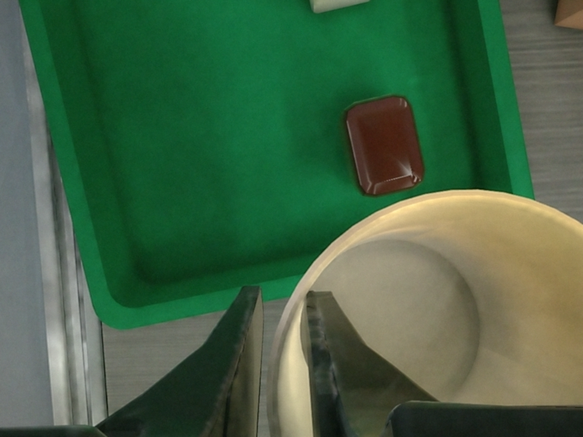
How far ahead of the fingertips is the dark reddish-brown block at (x=393, y=157), measured along the gripper's pointing direction? I need it in centimeters. Digits only.
16.1
side-to-side offset of the dark reddish-brown block at (x=393, y=157) from fingertips
I need it in centimeters. Digits only. Positive means left.
-5.1
